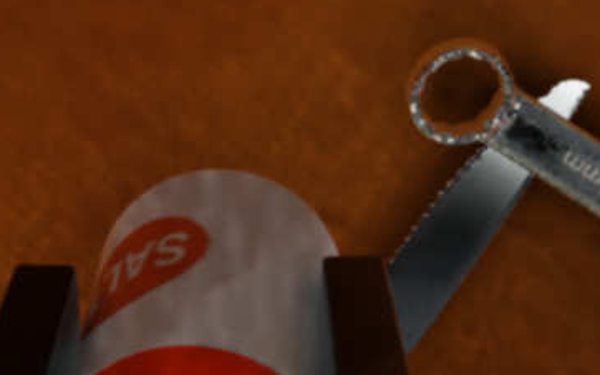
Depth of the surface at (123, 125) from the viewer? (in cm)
22.1 cm
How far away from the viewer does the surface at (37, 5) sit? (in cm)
21.4 cm
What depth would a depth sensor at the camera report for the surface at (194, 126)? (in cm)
22.1 cm
